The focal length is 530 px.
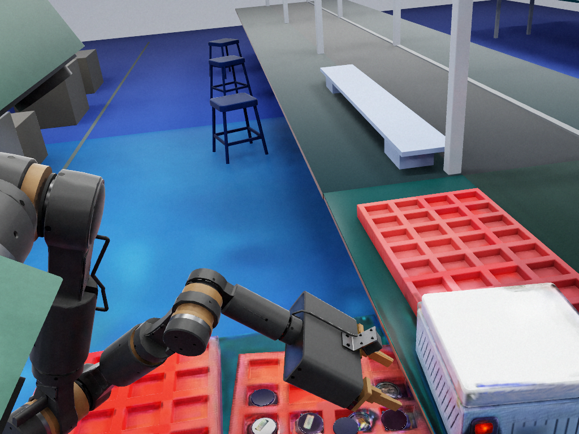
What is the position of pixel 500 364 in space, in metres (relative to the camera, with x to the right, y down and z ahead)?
(0.275, 0.192, 0.698)

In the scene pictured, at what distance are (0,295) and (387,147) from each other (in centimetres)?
153.7

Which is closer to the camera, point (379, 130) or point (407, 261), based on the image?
point (407, 261)

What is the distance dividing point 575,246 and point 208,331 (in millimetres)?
929

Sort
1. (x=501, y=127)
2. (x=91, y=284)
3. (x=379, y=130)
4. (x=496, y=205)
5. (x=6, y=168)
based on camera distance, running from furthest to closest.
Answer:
1. (x=501, y=127)
2. (x=379, y=130)
3. (x=496, y=205)
4. (x=91, y=284)
5. (x=6, y=168)

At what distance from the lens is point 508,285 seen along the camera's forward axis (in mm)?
1015

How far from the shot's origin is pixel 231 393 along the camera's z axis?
106.4 cm

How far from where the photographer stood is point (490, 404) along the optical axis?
675 millimetres

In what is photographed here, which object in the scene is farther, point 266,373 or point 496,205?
point 496,205

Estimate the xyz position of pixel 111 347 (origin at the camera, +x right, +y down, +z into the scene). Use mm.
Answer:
(-242, 177, 726)

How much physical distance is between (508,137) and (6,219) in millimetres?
1713

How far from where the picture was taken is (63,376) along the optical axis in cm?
68.9

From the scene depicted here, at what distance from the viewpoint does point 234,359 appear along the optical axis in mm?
1152

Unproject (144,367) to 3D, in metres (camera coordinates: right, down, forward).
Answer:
(-0.187, 0.193, 0.689)

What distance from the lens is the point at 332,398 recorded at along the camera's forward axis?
65.1 centimetres

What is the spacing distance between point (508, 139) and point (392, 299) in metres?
1.01

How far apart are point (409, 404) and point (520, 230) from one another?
0.49 m

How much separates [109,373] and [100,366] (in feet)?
0.07

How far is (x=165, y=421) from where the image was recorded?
91.9 centimetres

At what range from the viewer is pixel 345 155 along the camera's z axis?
5.892ft

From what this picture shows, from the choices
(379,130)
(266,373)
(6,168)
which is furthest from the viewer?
(379,130)

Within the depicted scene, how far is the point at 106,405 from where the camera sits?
964 mm

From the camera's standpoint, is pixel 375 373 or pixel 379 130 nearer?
pixel 375 373
